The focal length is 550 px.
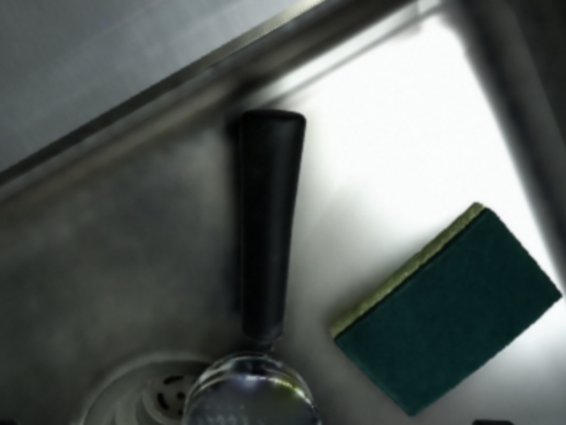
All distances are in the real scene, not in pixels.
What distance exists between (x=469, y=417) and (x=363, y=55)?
8.94 inches

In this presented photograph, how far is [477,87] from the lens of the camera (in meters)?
0.292

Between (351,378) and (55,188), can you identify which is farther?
(351,378)

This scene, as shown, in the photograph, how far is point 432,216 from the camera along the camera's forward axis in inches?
12.14

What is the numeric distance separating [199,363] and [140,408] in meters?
0.083

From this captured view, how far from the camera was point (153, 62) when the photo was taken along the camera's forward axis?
0.501 ft

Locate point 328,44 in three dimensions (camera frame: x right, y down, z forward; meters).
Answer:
(0.022, -0.080, 0.266)

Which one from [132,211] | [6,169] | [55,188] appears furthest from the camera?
[132,211]

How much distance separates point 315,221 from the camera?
302mm

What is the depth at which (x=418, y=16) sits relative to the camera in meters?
0.275

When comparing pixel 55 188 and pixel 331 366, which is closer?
pixel 55 188

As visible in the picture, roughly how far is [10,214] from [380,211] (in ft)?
0.621

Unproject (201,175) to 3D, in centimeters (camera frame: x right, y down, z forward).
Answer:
(-4.2, -1.9, 28.4)

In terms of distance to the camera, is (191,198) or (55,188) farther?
(191,198)

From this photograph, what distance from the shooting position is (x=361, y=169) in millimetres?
297

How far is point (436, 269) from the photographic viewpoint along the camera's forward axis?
296 mm

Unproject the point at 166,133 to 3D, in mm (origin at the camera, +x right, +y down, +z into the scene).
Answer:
(-56, -38, 266)

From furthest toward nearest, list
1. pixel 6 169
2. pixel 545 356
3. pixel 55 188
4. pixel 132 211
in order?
pixel 545 356, pixel 132 211, pixel 55 188, pixel 6 169

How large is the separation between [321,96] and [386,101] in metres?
0.034

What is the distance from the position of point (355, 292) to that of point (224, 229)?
0.274 feet

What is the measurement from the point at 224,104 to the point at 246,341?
0.445 feet

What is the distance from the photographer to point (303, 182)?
0.965 ft

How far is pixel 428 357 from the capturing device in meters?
0.310
